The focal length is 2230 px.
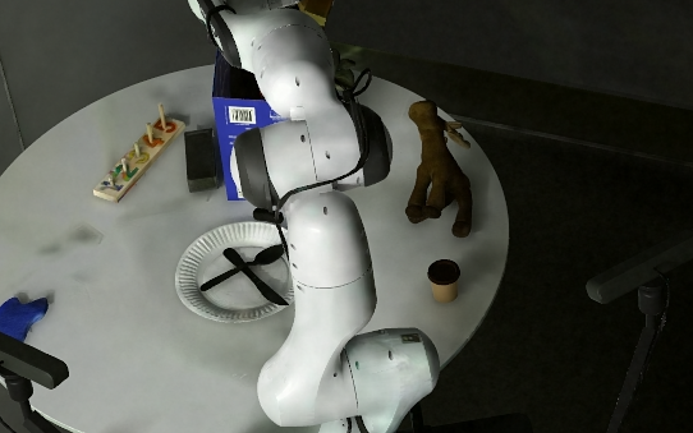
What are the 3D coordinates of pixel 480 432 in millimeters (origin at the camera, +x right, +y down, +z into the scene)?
(210, 340, 3514)

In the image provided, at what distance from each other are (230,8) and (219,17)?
29mm

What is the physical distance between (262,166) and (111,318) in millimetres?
721

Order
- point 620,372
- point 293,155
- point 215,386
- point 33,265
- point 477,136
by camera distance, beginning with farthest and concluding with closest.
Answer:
point 477,136
point 620,372
point 33,265
point 215,386
point 293,155

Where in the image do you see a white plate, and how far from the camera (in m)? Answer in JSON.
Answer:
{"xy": [188, 276], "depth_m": 3.625}

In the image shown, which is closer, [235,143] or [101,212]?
[235,143]

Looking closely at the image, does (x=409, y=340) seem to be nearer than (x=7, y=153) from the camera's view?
Yes

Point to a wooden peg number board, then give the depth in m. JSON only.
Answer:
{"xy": [169, 130], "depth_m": 3.881}

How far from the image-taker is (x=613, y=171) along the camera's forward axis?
17.290 ft

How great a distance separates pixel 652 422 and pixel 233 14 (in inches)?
74.87

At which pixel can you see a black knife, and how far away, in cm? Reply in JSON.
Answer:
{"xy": [264, 288], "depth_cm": 358.2}

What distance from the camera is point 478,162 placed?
3.770 metres

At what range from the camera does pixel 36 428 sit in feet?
10.048

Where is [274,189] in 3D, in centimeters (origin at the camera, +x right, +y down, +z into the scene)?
(-9.6, -3.6, 296.4)

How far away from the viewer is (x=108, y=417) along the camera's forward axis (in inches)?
135.39

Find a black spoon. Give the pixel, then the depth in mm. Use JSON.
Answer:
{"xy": [264, 257], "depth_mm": 3647}

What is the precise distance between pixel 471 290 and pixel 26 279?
2.411ft

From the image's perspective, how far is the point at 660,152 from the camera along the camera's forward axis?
527.9 centimetres

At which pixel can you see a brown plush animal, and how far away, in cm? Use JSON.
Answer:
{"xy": [436, 169], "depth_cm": 363.5}

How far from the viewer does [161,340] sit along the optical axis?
3.544 metres

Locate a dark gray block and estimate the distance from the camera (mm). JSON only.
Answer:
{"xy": [205, 151], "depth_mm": 3809}

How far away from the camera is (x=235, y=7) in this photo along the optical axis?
3257mm

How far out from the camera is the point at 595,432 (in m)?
4.705
